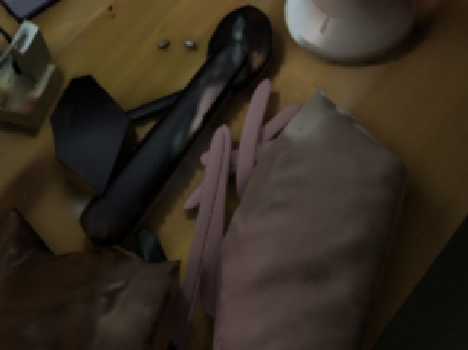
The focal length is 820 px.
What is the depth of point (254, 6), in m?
1.00
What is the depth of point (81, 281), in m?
0.81
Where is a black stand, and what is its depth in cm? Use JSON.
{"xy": [92, 155], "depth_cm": 91.4}
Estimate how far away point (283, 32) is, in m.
1.01
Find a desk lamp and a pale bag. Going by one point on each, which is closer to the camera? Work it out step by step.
Desk lamp: pixel (352, 8), depth ≈ 93.8 cm
Pale bag: pixel (285, 234), depth ≈ 79.4 cm
Compare the depths: 79.4 < 93.8
Closer: pale bag
